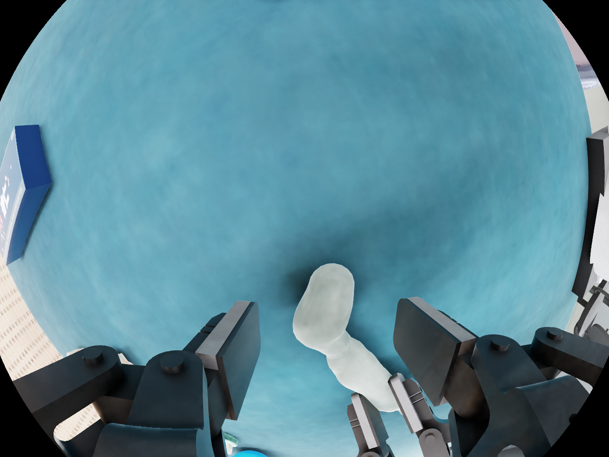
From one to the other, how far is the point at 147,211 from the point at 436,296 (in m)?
0.159

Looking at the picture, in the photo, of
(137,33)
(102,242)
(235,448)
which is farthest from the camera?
(235,448)

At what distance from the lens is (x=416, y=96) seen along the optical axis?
7.8 centimetres

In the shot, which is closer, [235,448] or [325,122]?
[325,122]

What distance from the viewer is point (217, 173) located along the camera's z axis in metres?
0.089

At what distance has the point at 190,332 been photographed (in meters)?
0.117

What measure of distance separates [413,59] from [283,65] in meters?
0.057

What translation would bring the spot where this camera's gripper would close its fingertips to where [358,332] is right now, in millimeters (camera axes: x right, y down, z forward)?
(21, 22, 41)

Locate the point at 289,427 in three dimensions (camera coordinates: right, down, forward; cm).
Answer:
(-1.4, 19.0, 15.8)

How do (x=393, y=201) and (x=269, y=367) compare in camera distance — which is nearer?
(x=393, y=201)

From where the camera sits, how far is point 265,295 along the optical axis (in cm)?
10.7

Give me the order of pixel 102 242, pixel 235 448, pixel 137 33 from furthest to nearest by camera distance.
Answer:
pixel 235 448 > pixel 102 242 > pixel 137 33

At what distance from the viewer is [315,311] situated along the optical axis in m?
0.080

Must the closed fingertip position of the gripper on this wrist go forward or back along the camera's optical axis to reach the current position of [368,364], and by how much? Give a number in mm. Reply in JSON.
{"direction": "forward", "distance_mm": 18}

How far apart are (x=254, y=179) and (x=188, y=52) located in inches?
2.73

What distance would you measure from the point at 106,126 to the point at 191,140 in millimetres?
58

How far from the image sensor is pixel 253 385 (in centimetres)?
13.3

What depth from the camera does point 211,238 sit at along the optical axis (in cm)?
9.8

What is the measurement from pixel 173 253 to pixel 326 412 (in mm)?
171

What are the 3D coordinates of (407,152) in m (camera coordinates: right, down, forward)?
(0.044, -0.032, 0.086)

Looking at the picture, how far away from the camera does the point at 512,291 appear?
111mm

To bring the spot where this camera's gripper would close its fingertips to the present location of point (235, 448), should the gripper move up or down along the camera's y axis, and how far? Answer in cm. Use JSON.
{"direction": "down", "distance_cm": 25.8}

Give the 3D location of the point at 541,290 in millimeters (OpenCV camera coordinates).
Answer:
(205, 53, 114)

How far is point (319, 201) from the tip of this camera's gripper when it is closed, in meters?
0.051

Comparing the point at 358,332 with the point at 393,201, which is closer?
the point at 393,201

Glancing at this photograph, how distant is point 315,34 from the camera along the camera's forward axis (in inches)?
2.76

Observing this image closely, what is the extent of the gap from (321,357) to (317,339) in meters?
0.052
